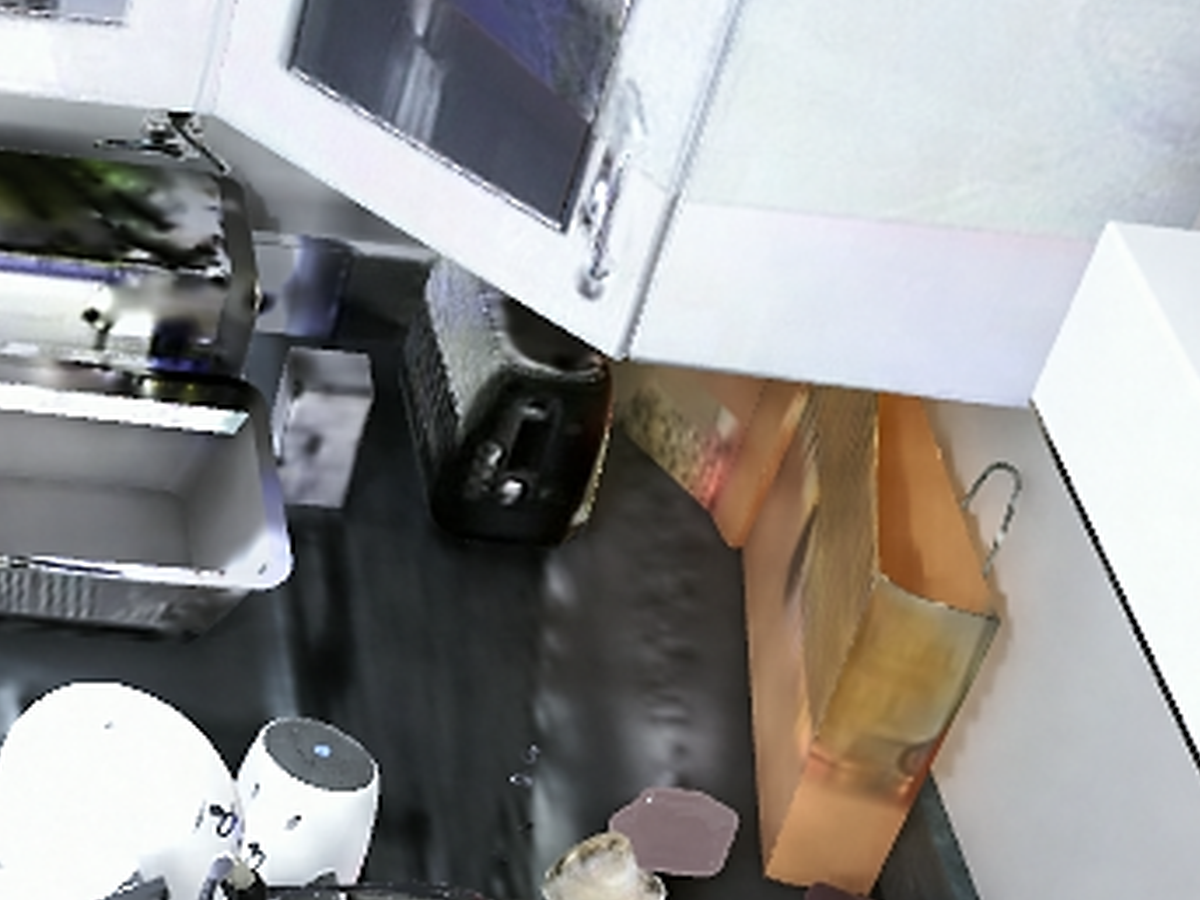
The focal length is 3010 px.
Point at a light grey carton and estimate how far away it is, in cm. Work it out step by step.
Pixel: (320, 439)
Edges: (298, 504), (337, 350)
Apparent size = √((337 - 298)² + (504 - 350)²) = 159 px
True size ≈ 14.0 cm
Depth = focal length · true size / apparent size = 3010 · 14.0 / 159 = 265.0 cm
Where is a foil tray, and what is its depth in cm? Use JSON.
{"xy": [40, 520], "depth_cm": 254.5}
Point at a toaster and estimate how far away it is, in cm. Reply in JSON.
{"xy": [127, 267], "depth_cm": 253.3}
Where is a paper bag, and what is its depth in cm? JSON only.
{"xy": [862, 607], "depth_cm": 226.4}
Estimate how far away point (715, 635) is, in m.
2.62
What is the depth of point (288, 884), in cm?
170.4
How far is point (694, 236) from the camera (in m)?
2.02
